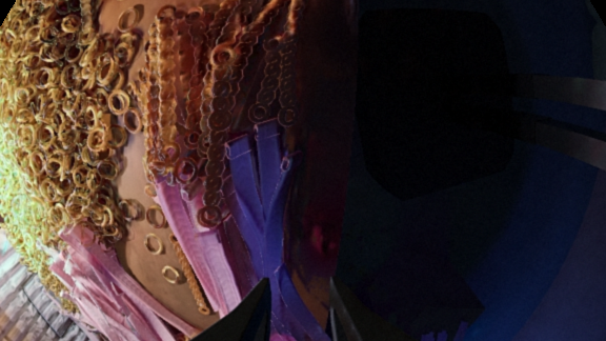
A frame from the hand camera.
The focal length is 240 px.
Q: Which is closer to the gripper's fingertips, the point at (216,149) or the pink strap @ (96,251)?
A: The point at (216,149).
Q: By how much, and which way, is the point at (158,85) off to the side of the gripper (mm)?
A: 107 mm left.
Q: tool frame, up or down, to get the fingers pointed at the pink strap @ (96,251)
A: Down.
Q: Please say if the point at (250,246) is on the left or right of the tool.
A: Left.
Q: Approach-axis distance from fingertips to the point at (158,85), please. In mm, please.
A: 85 mm.
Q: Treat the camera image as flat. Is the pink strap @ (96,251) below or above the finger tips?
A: Above.
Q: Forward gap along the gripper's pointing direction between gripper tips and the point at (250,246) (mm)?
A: 102 mm.
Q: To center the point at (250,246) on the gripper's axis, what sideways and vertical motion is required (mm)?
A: 46 mm left / 49 mm down.
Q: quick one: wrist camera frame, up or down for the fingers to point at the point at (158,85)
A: Up.
